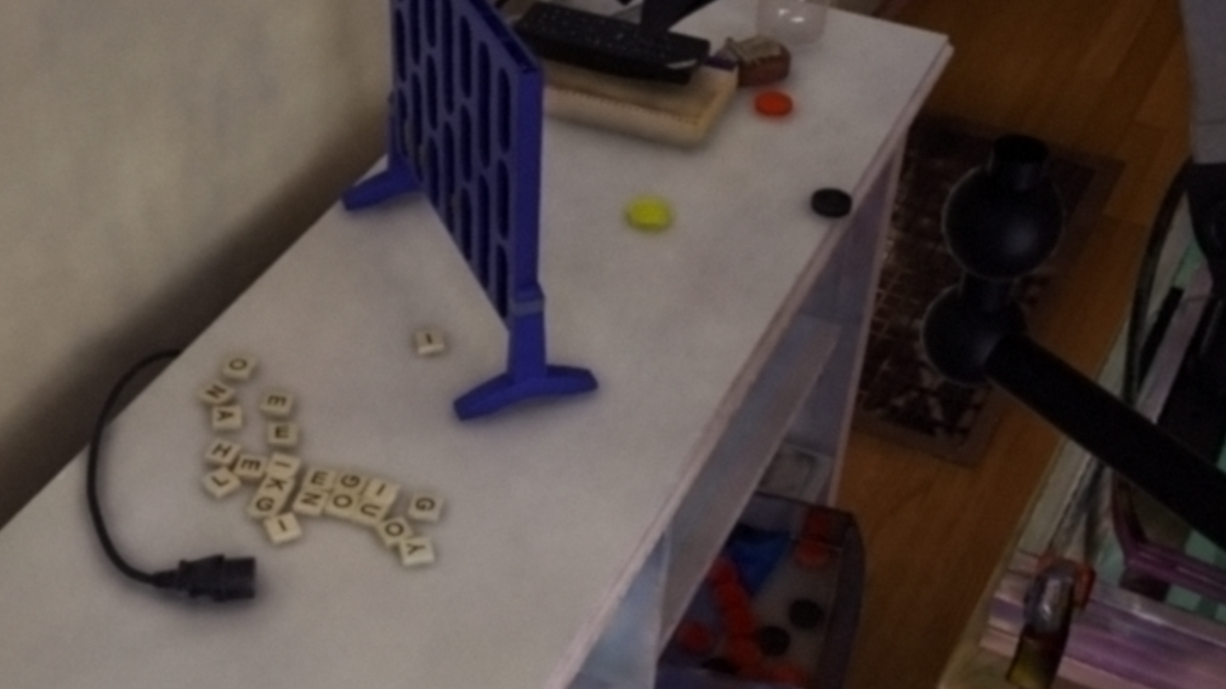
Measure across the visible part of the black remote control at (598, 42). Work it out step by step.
Real size ≈ 16.4 cm
Edges: (515, 23), (700, 67)
Apparent size = √((700 - 515)² + (67 - 23)²) = 190 px
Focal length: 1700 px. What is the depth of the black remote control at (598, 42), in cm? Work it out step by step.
Depth = focal length × real size / apparent size = 1700 × 16.4 / 190 = 146.7 cm
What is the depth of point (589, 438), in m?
1.131
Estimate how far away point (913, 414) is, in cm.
211.7
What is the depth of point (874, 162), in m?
1.400
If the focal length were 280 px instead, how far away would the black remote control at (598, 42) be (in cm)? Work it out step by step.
Depth = focal length × real size / apparent size = 280 × 16.4 / 190 = 24.2 cm
